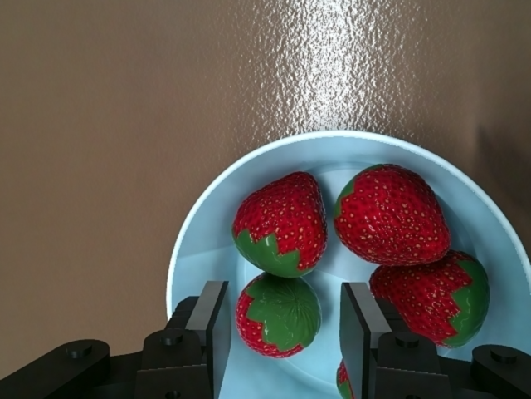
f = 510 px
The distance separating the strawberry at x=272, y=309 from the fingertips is 0.031 meters.
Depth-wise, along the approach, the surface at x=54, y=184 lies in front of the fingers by 0.094 meters.
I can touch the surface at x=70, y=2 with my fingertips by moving 0.094 meters left, 0.107 meters up and 0.094 meters forward.
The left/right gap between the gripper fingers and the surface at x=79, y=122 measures 0.093 meters left.
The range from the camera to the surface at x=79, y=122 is 0.232 meters.
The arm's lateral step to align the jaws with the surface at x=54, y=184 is 0.108 meters left.
